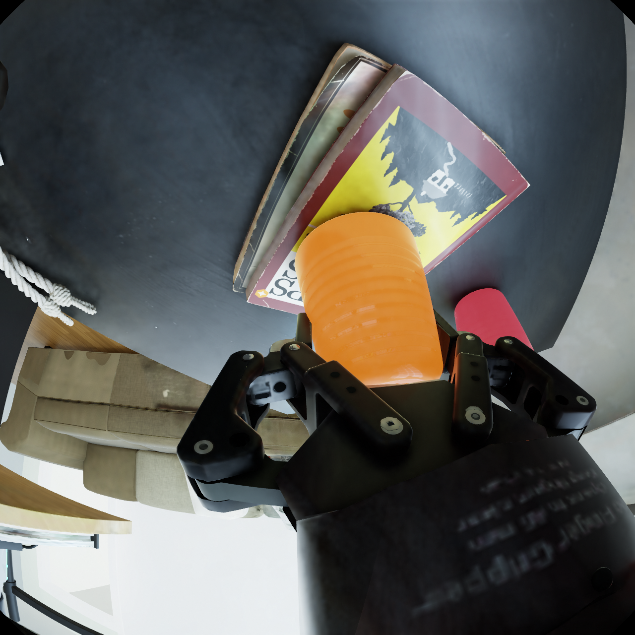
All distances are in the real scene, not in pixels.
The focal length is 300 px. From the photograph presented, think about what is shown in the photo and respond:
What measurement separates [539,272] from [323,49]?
0.27 meters

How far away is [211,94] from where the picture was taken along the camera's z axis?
11.2cm

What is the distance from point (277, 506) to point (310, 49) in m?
1.72

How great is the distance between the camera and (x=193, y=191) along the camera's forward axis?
0.530 feet

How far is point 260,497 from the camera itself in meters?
0.07

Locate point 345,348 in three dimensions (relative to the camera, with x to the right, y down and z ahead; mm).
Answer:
(11, 13, 122)

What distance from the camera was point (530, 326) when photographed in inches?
13.22

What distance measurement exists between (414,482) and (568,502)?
2.5cm

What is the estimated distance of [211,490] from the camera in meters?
0.07

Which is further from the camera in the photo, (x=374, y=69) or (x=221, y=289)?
(x=221, y=289)

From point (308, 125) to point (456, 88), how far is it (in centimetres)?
8.2

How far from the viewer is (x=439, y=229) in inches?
6.41

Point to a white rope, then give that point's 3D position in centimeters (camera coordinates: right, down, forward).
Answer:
[47, 306], at (-28.4, -1.2, 22.3)

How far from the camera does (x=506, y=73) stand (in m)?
0.10

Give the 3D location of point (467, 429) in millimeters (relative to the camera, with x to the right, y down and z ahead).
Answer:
(39, 29, 68)

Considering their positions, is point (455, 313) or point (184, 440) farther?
point (455, 313)

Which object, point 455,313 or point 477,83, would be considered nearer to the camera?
point 477,83

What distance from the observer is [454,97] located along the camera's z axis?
0.11 m
